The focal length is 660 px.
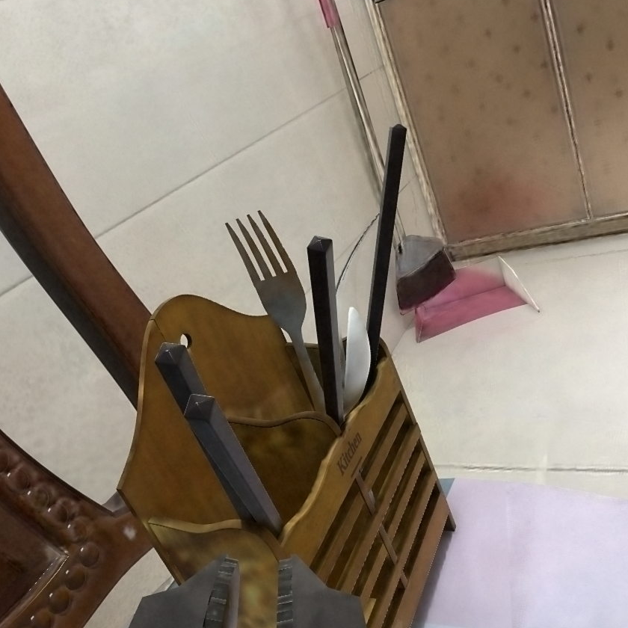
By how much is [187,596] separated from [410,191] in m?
1.754

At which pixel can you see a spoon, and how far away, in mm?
(361,368), 319 mm

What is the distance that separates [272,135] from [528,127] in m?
0.738

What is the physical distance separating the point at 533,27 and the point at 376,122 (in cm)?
40.9

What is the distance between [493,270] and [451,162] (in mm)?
323

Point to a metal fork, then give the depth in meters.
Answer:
(279, 291), 0.365 meters

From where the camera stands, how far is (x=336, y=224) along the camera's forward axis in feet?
4.685

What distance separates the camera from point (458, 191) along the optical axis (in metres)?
1.808

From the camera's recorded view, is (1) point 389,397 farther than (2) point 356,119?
No

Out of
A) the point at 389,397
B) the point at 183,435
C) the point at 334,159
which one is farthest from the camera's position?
the point at 334,159

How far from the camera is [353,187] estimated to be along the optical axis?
1.515 m

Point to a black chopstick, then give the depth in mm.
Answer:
(241,475), 199 mm

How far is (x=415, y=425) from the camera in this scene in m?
0.365

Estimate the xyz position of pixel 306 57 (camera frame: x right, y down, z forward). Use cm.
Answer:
(-1.7, -54.3, 139.4)

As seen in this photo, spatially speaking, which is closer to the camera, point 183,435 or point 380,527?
point 183,435

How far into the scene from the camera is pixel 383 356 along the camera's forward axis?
349 mm

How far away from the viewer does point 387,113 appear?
1.720 metres

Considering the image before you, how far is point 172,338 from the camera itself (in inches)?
11.80

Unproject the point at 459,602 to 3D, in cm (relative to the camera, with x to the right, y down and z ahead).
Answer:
(7.7, 15.4, 35.1)

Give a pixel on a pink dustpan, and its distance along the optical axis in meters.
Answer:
(466, 299), 1.697 meters

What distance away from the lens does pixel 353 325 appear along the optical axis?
0.316 metres
